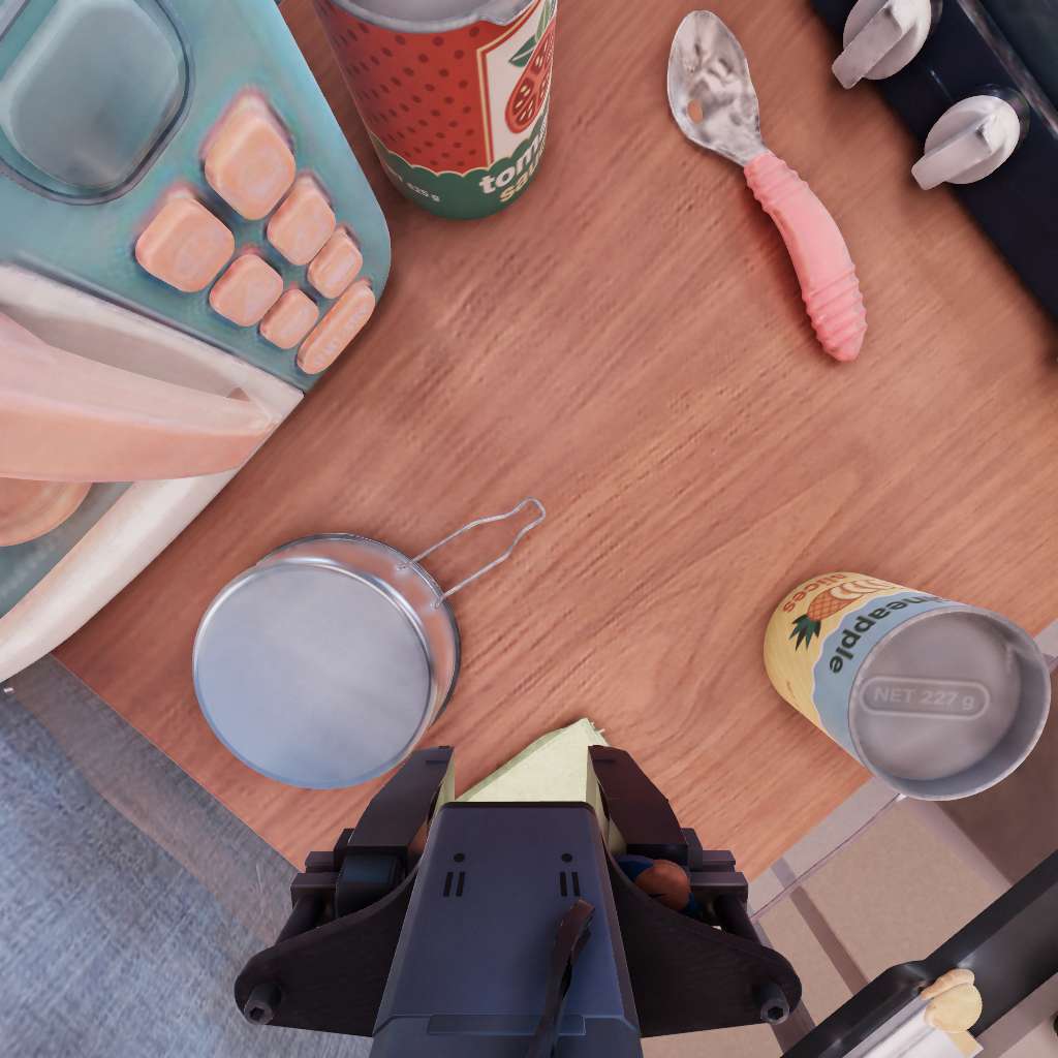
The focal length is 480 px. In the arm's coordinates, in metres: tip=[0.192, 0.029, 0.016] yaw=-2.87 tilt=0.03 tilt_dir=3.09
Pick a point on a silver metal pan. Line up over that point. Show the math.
Silver metal pan: at (319, 703)
Spot straight below the gripper: (519, 690)
Offset right in the picture ≈ -0.073 m
Offset up in the picture ≈ 0.011 m (measured in the arm's xy plane; from this camera angle, the point appears below the landing spot)
Picture right, in the arm's axes = (cos(yaw), sin(yaw)) = (cos(-2.87), sin(-2.87)) = (-0.963, -0.268)
Picture up, in the arm's axes = (-sin(yaw), cos(yaw)) = (0.268, -0.963)
Move = offset right × picture right + offset up × picture up = -0.073 × (-0.963, -0.268) + 0.011 × (0.268, -0.963) = (0.073, 0.009) m
Target = tip + move = (0.192, 0.029) + (0.073, 0.009) = (0.265, 0.038) m
Length of the move = √(0.073² + 0.009²) = 0.074 m
Already lined up (within 0.02 m)? 0.074 ≥ 0.02, so no
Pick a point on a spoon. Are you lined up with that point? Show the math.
Spoon: at (703, 65)
Spot straight below the gripper: (519, 690)
Offset right in the picture ≈ 0.069 m
Offset up in the picture ≈ 0.245 m
Picture right, in the arm's axes = (cos(yaw), sin(yaw)) = (cos(-2.87), sin(-2.87)) = (-0.963, -0.268)
Picture up, in the arm's axes = (-sin(yaw), cos(yaw)) = (0.268, -0.963)
Move = offset right × picture right + offset up × picture up = 0.069 × (-0.963, -0.268) + 0.245 × (0.268, -0.963) = (-0.001, -0.254) m
Target = tip + move = (0.192, 0.029) + (-0.001, -0.254) = (0.191, -0.225) m
Length of the move = √((-0.001)² + (-0.254)²) = 0.254 m
Lined up (within 0.02 m)? 0.254 ≥ 0.02, so no
